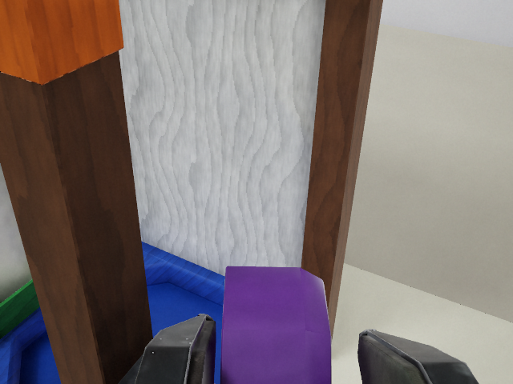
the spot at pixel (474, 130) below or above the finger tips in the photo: above
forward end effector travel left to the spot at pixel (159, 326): 122 millimetres
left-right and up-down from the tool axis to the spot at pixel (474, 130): right: 158 millimetres / down: 30 millimetres
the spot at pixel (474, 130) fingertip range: 357 millimetres
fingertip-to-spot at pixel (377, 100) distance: 377 millimetres
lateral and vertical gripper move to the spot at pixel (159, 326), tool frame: left: 46 millimetres / down: 73 millimetres
